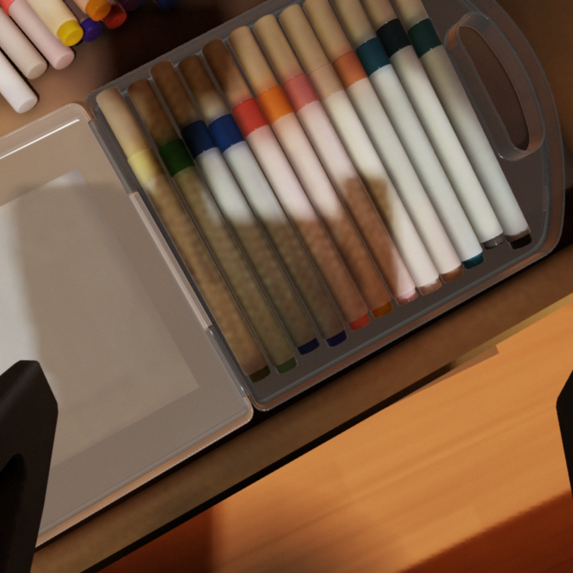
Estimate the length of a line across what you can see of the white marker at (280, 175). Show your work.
Real span ≈ 12.6 cm
Edge pixels: (209, 41), (361, 327)
Apparent span = sqrt((361 - 209)^2 + (327 - 41)^2) = 324 px
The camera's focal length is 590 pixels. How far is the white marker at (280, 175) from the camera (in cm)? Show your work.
Distance = focal length * real span / apparent span = 590 * 12.6 / 324 = 22.9 cm
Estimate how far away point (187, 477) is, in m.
0.226
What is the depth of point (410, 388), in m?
0.190
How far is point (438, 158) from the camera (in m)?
0.246
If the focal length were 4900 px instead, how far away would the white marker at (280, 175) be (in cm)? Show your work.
Distance = focal length * real span / apparent span = 4900 * 12.6 / 324 = 190.6 cm
